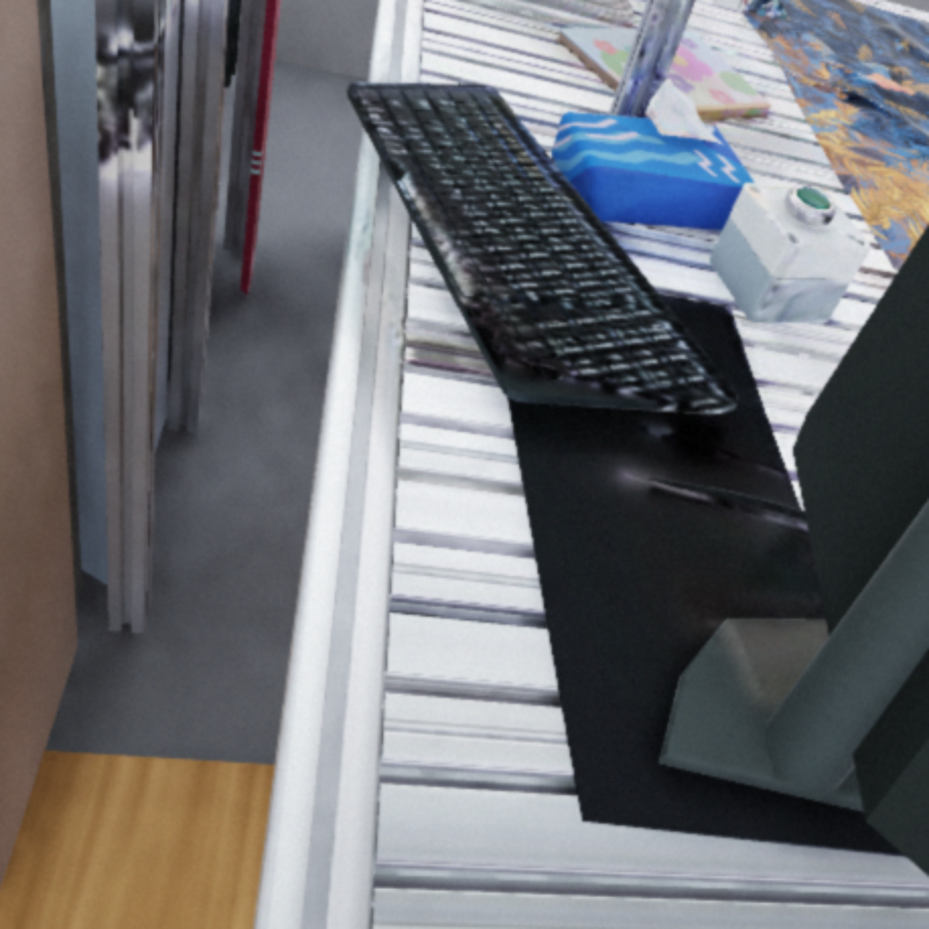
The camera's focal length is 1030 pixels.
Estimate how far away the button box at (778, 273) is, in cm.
70.7
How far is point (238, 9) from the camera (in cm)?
104.6
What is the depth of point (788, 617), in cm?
52.6
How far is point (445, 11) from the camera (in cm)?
93.6
